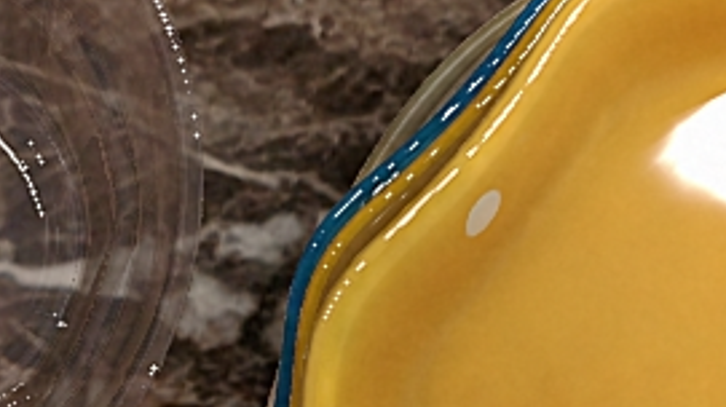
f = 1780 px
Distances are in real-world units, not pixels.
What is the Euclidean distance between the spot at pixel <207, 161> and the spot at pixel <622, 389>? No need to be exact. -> 8 cm
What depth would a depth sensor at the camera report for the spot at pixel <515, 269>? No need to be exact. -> 21 cm
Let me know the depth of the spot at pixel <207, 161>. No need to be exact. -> 27 cm
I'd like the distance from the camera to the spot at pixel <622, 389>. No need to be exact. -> 21 cm
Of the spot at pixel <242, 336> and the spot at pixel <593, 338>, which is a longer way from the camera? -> the spot at pixel <242, 336>
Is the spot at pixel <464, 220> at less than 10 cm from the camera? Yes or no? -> no
